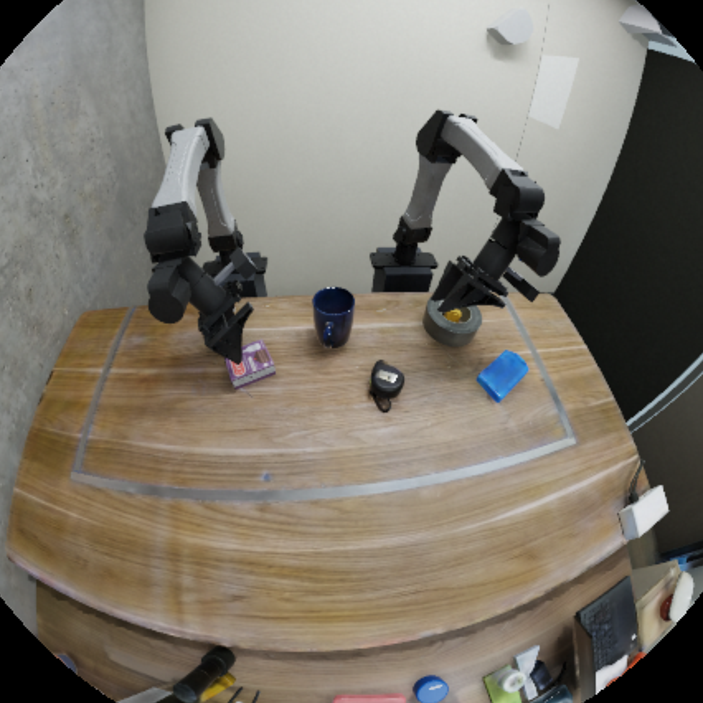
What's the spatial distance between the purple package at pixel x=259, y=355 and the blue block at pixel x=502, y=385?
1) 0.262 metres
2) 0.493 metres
2
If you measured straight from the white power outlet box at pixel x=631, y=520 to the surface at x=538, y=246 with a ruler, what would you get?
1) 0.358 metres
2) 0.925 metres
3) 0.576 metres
3
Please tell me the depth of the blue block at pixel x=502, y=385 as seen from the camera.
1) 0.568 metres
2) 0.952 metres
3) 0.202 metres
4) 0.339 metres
1
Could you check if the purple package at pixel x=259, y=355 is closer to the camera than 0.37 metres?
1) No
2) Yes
1
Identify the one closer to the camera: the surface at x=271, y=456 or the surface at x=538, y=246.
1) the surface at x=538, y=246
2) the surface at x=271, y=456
1
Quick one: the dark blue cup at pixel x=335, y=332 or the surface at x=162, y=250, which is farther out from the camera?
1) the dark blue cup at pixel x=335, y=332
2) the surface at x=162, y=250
1
